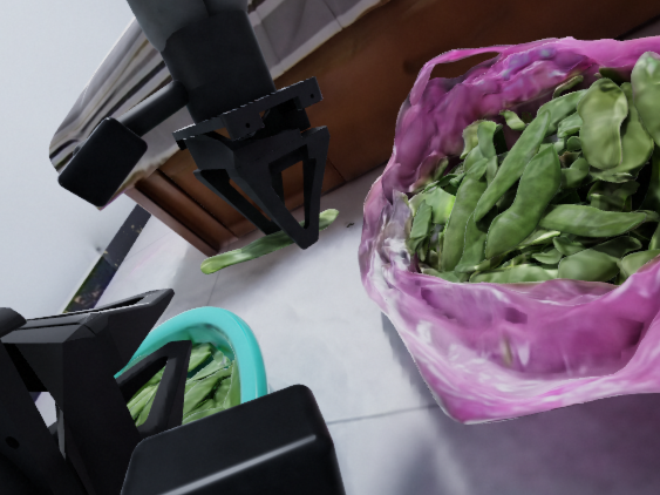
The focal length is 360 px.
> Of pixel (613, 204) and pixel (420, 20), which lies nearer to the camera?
pixel (613, 204)
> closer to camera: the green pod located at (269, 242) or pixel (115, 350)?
pixel (115, 350)
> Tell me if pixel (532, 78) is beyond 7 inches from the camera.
yes
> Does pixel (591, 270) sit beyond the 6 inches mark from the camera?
yes
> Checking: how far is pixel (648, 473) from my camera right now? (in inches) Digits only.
10.3
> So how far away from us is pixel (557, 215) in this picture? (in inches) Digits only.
12.3
